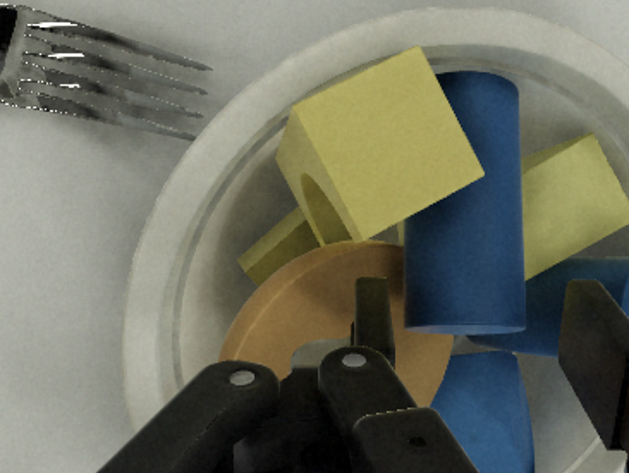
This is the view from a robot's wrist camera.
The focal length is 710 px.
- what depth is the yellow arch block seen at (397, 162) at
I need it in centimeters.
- 14 cm.
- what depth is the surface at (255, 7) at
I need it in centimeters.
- 20 cm.
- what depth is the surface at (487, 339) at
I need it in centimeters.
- 21 cm.
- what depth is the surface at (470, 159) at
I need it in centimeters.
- 14 cm.
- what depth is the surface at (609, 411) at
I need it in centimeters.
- 13 cm.
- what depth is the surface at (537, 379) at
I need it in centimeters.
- 23 cm.
